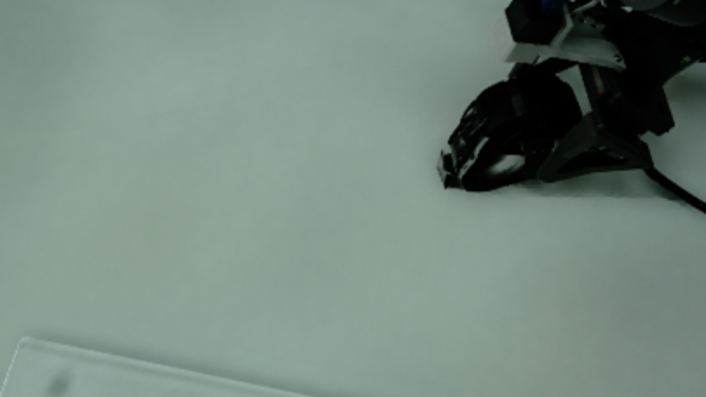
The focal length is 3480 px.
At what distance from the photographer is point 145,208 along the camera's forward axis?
2529 mm

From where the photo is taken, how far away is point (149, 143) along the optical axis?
256.3 cm

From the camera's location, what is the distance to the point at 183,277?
2.49m

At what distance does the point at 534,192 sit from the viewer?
253.6 cm

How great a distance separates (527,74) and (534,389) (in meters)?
0.23

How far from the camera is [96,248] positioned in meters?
2.51

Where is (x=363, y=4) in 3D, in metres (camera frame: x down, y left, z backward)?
(-0.148, -0.008, -2.641)

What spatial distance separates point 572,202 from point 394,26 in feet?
0.69

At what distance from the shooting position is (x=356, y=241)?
2511mm

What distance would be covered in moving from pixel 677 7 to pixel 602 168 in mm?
166

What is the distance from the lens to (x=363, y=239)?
2.51 m

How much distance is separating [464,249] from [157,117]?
0.26m

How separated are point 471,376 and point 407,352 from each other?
0.163 ft

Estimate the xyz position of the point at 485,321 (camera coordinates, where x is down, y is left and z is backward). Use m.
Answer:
(0.087, -0.094, -2.469)

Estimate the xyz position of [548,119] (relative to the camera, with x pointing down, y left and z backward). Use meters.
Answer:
(-0.057, -0.139, -2.482)

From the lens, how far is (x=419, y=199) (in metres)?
2.53

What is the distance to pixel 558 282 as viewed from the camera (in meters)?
2.49
